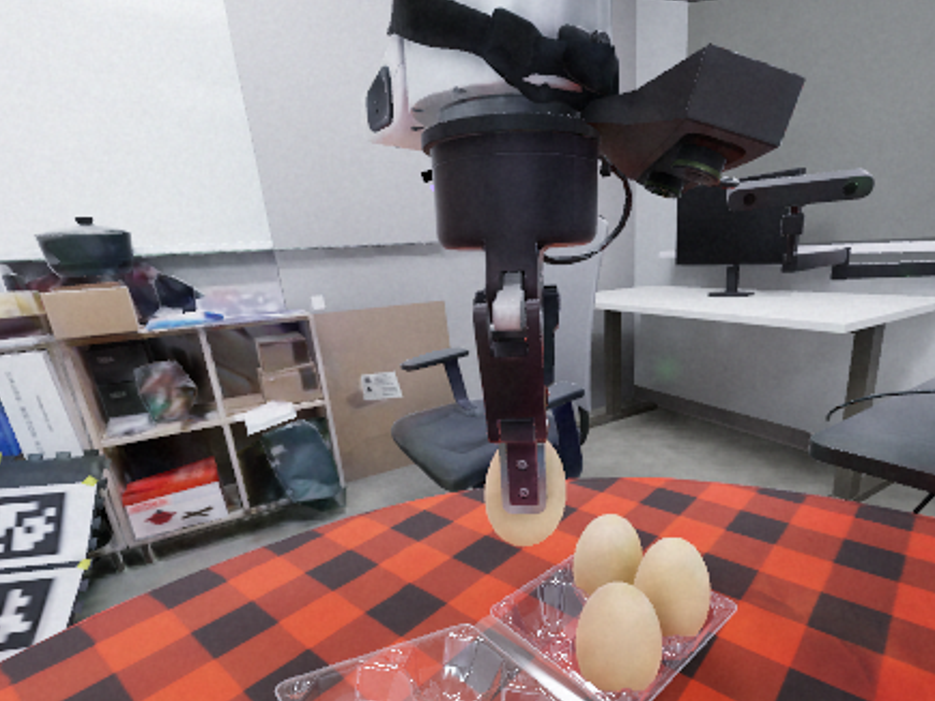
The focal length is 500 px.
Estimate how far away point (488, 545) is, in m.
0.420
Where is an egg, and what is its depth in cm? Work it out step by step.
Pixel: (620, 616)
Opposite edges: (576, 636), (662, 636)
Size in the image = 662 - 576 = 86 px
Real size ~ 4.2 cm
Depth = focal length * real size / size in the image = 500 * 4.2 / 86 = 24.4 cm
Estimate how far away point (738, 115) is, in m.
0.167
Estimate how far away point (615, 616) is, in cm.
24.4
